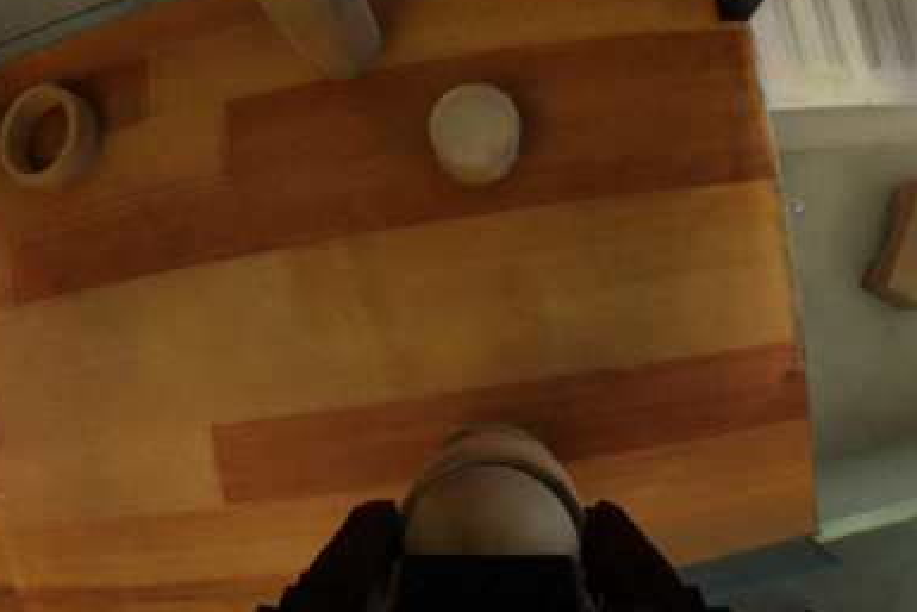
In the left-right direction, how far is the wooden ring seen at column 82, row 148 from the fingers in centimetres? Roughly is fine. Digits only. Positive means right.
-16
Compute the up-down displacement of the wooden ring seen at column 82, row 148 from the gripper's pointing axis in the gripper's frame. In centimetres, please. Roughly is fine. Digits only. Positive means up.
+10
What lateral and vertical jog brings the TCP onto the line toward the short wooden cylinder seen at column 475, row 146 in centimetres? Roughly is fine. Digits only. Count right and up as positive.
(-1, +9)
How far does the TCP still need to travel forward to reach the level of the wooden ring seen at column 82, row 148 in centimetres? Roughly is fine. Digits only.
9
